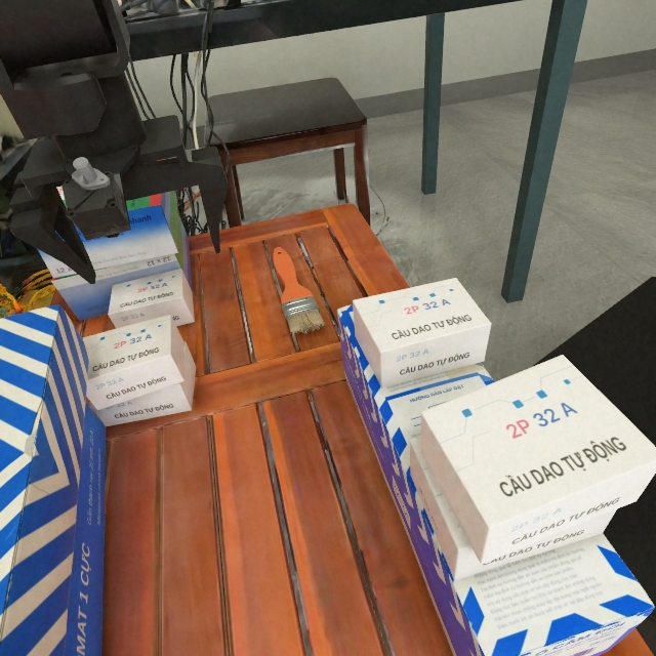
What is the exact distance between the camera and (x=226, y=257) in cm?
59.4

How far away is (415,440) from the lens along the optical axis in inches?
9.19

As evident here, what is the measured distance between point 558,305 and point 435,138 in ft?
2.41

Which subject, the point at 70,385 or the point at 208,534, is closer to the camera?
the point at 70,385

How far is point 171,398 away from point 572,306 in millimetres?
1102

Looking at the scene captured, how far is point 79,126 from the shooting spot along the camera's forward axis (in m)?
0.28

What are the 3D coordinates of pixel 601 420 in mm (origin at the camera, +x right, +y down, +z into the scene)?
(110, 38, 190)

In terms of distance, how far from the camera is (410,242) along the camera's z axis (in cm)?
149.5

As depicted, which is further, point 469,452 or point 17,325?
point 17,325

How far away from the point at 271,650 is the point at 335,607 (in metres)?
0.04

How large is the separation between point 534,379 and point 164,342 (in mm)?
278

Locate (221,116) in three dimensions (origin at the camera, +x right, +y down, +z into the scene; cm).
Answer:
(-29.0, -57.9, 128.4)

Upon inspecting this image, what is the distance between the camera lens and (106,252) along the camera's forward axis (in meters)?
0.48

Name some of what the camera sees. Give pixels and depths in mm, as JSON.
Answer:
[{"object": "breaker box", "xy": [390, 326], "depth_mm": 295}]

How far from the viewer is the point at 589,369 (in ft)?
2.37

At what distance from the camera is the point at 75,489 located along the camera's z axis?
25.6cm

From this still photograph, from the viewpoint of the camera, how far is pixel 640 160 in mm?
1743

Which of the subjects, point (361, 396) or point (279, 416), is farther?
point (279, 416)
